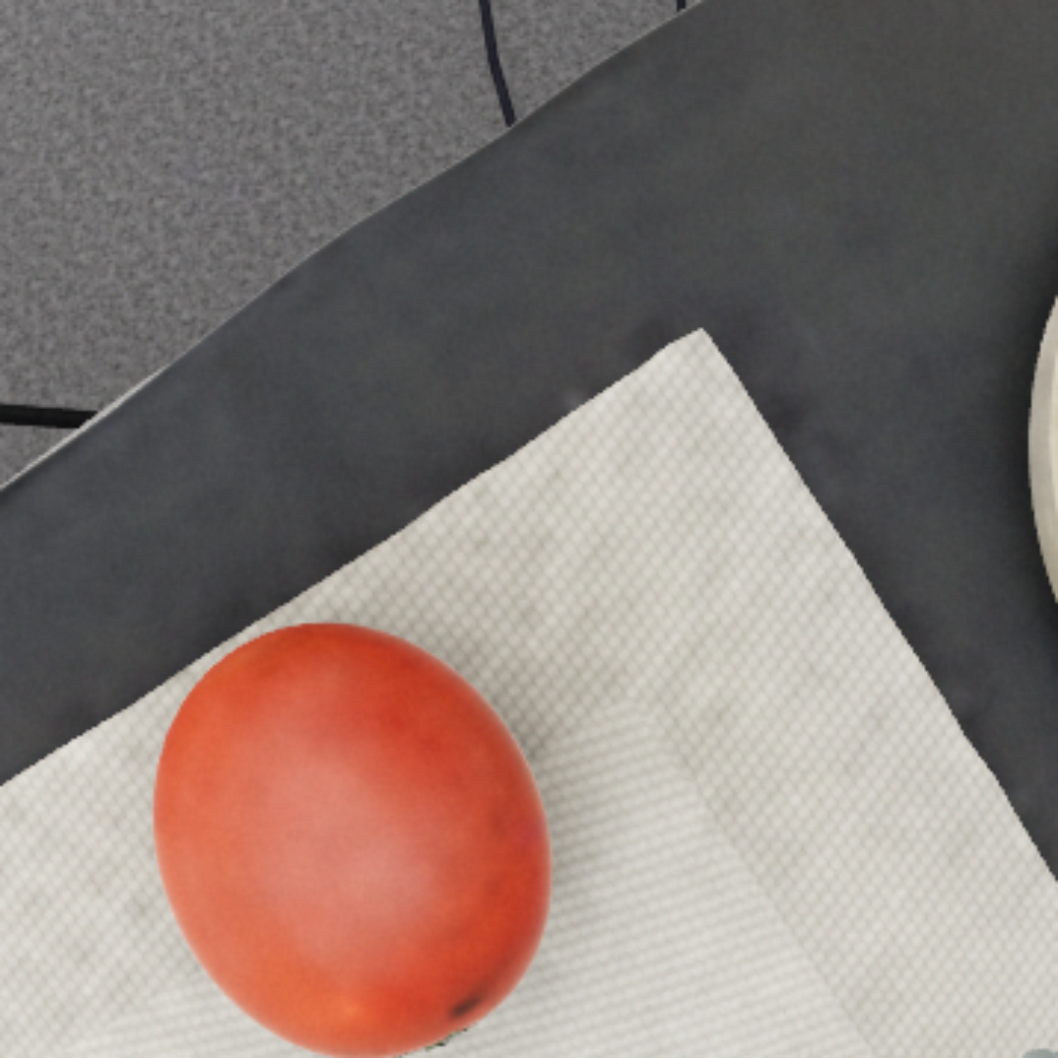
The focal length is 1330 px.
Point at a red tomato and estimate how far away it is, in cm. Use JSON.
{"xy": [347, 888], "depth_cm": 15.2}
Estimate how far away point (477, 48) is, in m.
1.096
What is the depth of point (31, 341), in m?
1.049
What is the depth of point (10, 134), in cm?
107.9
